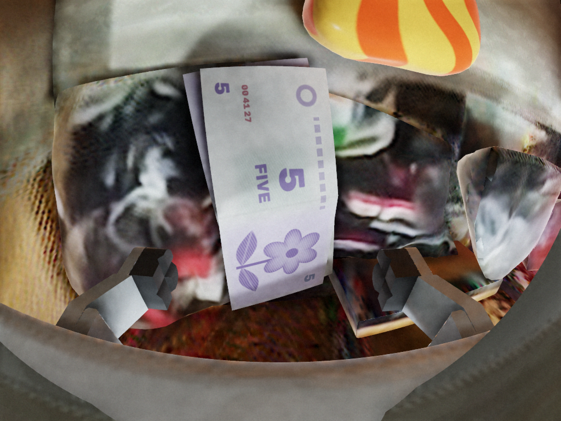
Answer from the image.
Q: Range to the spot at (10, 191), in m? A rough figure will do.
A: 0.08 metres
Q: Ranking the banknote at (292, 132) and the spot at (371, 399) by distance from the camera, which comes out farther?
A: the banknote at (292, 132)
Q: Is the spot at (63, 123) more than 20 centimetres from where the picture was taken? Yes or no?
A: no
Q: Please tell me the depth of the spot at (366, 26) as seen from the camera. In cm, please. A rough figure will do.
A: 9 centimetres
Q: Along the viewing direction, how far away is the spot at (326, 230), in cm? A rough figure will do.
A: 15 centimetres
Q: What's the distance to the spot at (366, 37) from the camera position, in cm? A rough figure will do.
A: 9 centimetres
